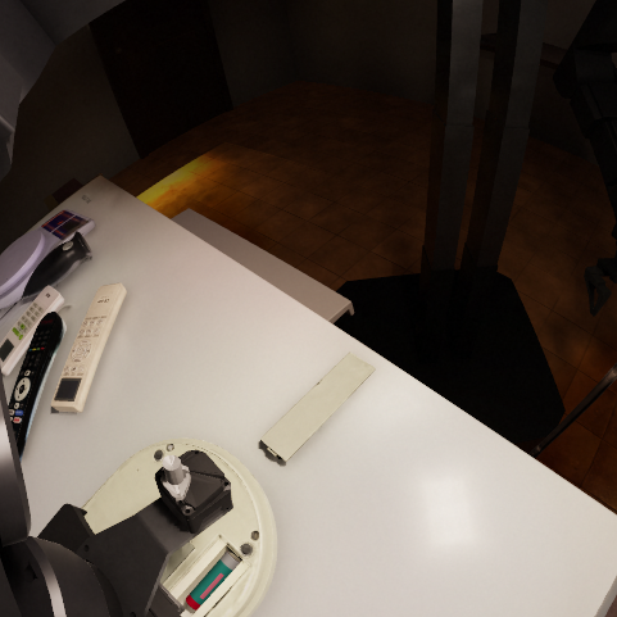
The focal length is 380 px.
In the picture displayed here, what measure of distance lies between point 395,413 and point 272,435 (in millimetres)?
99

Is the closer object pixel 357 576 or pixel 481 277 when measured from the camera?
pixel 357 576

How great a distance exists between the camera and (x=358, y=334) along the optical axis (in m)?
1.078

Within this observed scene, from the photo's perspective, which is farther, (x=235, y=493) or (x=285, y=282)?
(x=285, y=282)

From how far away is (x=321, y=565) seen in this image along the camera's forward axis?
223 millimetres

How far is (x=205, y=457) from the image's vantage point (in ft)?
0.501

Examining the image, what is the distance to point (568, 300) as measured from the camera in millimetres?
1311

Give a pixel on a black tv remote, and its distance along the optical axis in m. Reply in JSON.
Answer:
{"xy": [55, 332], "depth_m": 0.406}

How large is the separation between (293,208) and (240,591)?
75.27 inches

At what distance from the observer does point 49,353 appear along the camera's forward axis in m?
0.391

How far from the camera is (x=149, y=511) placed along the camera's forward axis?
0.144 meters

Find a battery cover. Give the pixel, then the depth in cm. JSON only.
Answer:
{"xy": [280, 436], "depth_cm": 28.1}

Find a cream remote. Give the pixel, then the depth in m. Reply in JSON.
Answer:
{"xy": [84, 345], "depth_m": 0.379}

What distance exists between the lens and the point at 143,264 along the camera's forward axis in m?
0.479

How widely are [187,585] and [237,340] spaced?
0.738 ft

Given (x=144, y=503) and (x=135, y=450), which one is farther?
(x=135, y=450)

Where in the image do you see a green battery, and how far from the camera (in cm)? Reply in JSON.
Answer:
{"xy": [213, 583], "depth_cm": 19.8}

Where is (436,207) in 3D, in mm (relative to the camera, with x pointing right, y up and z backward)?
(215, 179, -615)

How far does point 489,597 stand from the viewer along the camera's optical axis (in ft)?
0.599

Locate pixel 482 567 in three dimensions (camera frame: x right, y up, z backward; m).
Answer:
(0.117, -0.177, -0.198)

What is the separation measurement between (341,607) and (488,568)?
10.7 cm
